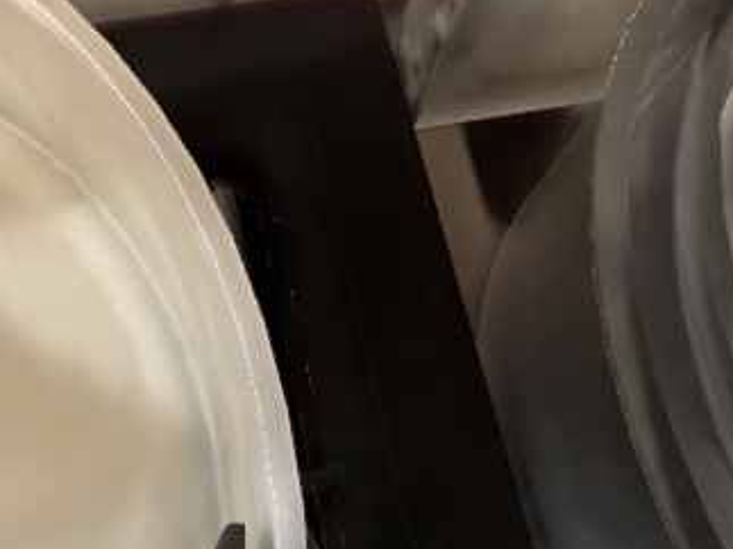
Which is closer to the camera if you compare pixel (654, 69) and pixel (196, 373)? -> Pixel (196, 373)
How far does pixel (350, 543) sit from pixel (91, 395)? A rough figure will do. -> Around 11 cm
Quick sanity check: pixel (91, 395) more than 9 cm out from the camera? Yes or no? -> Yes
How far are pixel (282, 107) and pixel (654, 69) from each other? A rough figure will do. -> Around 14 cm
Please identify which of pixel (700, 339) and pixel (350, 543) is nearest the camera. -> Pixel (700, 339)
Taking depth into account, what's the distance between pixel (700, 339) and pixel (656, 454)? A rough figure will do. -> Around 3 cm
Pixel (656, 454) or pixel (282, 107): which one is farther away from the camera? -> Pixel (282, 107)
